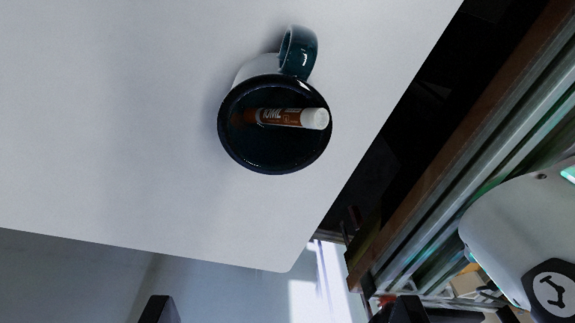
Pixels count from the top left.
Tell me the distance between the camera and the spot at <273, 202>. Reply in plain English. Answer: The camera's distance to the spot at <273, 202> comes out to 42.0 cm.
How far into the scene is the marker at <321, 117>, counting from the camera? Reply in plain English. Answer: The estimated depth of the marker at <321, 117> from the camera is 22.8 cm.
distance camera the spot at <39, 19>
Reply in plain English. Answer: As far as I can tell, the spot at <39, 19> is 25.8 cm from the camera.
